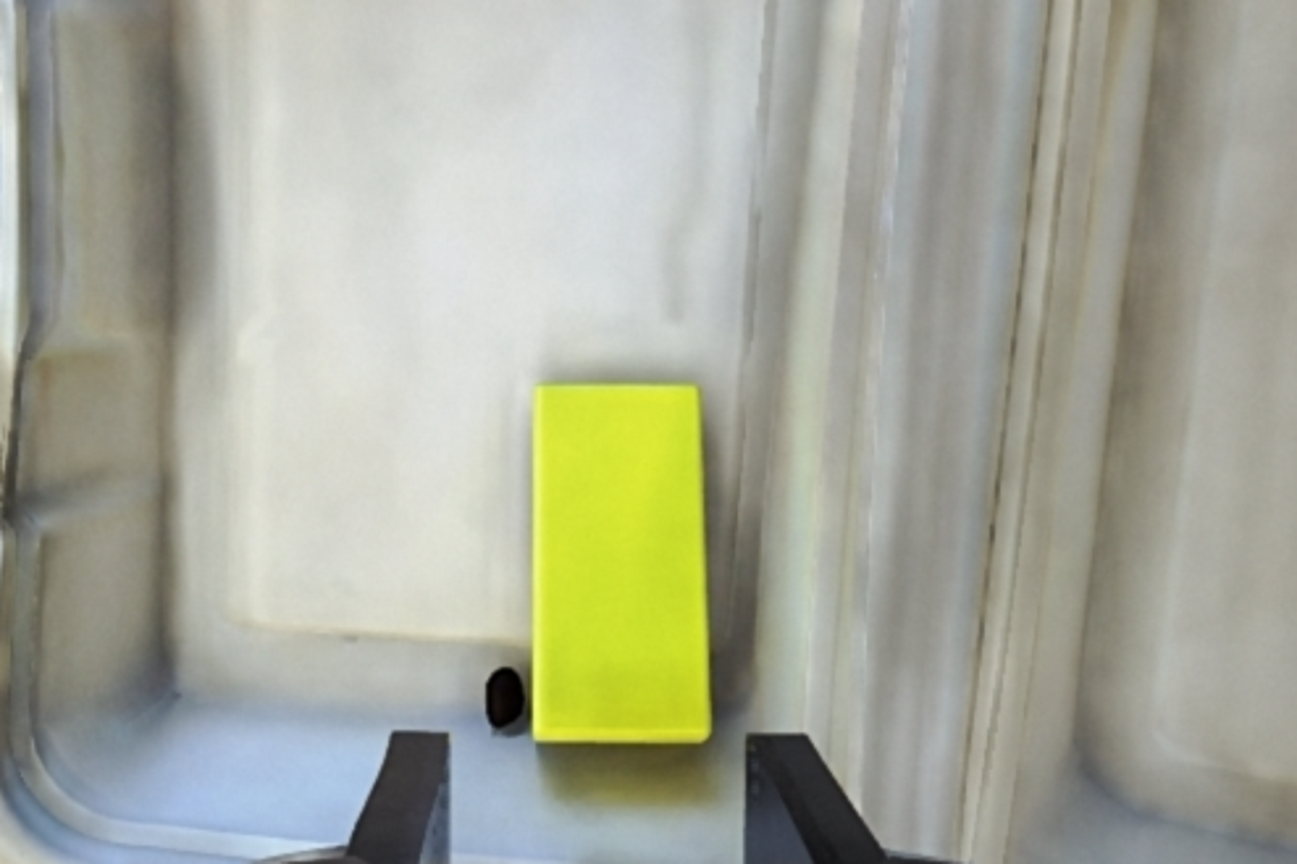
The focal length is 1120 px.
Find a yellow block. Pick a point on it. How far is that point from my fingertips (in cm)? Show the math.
Where the fingertips would meet: pixel (601, 806), depth ≈ 13.8 cm
Yellow block: pixel (636, 547), depth ≈ 18.7 cm
Forward = object depth - fingertip depth = 18.7 - 13.8 = 4.9 cm
Right of the fingertips ≈ 0.8 cm
Down from the fingertips ≈ -2.4 cm
Total distance = sqrt(forward^2 + right^2 + down^2) = sqrt(4.9^2 + 0.8^2 + (-2.4)^2) = 5.5 cm
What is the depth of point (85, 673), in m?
0.191
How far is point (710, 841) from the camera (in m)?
0.183
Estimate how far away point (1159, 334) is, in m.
0.182
